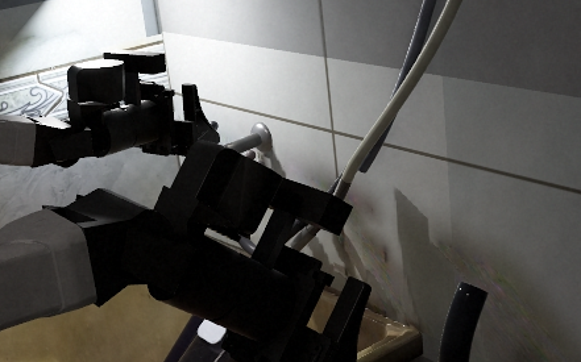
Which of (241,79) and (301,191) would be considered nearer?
(301,191)

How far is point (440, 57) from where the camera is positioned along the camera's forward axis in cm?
119.3

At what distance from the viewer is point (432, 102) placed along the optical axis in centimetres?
122.7

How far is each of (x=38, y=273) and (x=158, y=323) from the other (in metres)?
1.19

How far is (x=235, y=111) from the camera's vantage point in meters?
1.59

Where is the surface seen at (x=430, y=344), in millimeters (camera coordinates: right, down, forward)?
(196, 229, 1372)

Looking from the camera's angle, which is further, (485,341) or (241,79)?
(241,79)

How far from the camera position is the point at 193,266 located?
69.6 cm

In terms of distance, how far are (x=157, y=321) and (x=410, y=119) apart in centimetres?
73.7

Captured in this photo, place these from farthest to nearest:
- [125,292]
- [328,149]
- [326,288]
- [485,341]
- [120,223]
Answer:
[125,292], [326,288], [328,149], [485,341], [120,223]

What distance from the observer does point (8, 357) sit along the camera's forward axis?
1.62 m

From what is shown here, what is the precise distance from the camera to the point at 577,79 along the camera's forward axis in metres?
1.04

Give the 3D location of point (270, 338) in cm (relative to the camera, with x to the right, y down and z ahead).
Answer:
(-1.5, 12.3, 76.1)

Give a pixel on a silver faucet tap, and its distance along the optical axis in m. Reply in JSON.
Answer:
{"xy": [258, 136], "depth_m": 1.535}

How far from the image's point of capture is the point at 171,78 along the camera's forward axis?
1723 millimetres

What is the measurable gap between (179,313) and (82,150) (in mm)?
642

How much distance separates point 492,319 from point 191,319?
2.156 ft

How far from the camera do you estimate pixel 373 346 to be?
1.37 meters
